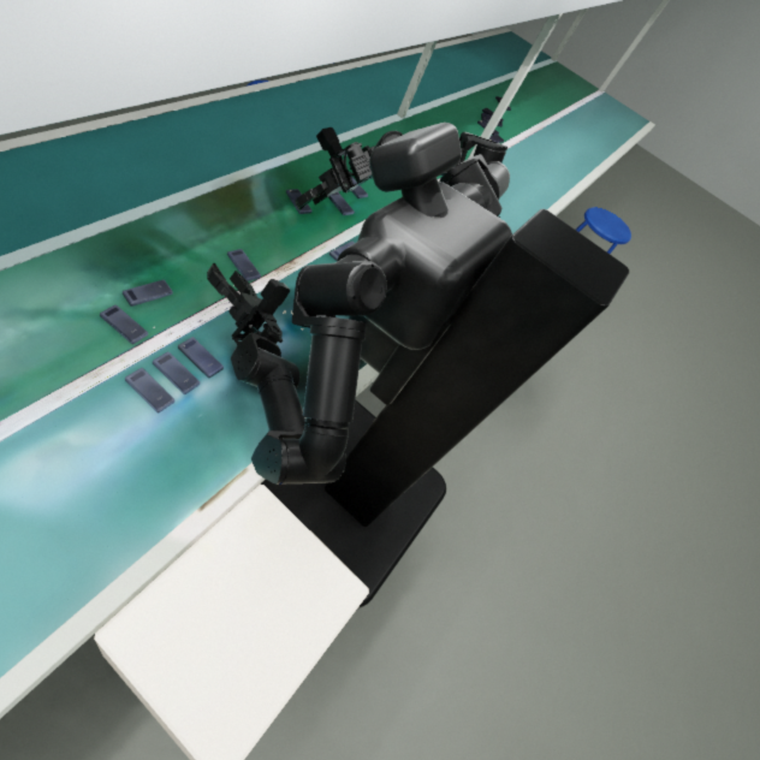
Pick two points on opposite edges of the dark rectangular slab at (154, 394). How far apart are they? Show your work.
Real span ≈ 11.4 cm
Edge pixels: (133, 372), (167, 407)
Apparent span = √((167 − 133)² + (407 − 372)²) = 49 px
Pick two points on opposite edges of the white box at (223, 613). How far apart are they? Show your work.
Real span ≈ 31.8 cm
Edge pixels: (175, 560), (294, 691)
Apparent span = √((294 − 175)² + (691 − 560)²) = 177 px
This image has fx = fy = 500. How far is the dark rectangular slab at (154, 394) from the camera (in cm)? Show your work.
Distance = focal length × real span ÷ apparent span = 500 × 11.4 ÷ 49 = 116.3 cm
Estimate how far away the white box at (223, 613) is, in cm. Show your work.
Distance = focal length × real span ÷ apparent span = 500 × 31.8 ÷ 177 = 89.8 cm
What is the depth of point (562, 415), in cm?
253.8
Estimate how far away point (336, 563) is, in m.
1.03
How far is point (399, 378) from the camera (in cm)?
105.3
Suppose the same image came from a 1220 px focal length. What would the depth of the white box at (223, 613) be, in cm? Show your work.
Distance = focal length × real span ÷ apparent span = 1220 × 31.8 ÷ 177 = 219.2 cm
